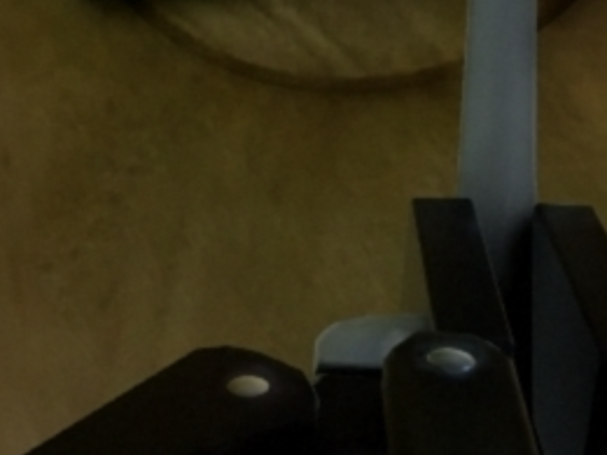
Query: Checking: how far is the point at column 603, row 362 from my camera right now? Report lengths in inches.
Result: around 5.3 in
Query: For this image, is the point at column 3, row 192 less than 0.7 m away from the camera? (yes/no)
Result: yes
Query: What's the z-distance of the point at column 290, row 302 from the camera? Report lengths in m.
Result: around 0.312 m
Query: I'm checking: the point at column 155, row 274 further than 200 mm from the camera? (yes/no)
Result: yes
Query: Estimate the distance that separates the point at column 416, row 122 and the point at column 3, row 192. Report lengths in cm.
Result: around 10.8 cm
